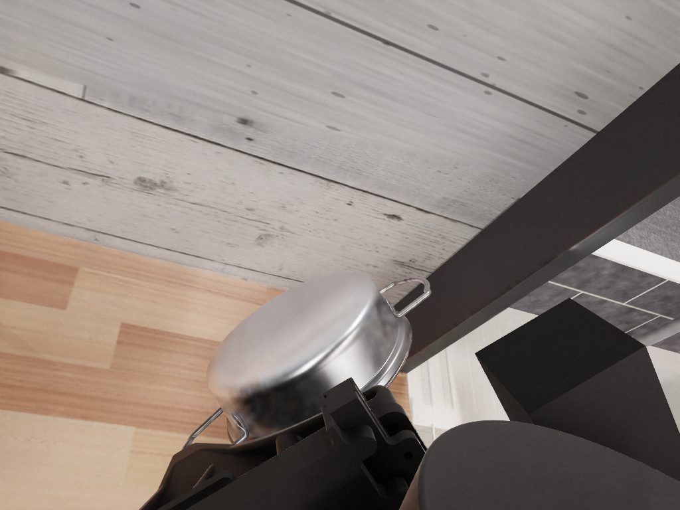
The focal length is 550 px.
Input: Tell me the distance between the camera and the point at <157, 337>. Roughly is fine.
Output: about 34 cm
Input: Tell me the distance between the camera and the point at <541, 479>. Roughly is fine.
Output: about 6 cm
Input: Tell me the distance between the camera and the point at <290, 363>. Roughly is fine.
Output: about 21 cm
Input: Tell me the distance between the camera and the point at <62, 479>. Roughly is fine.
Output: about 28 cm
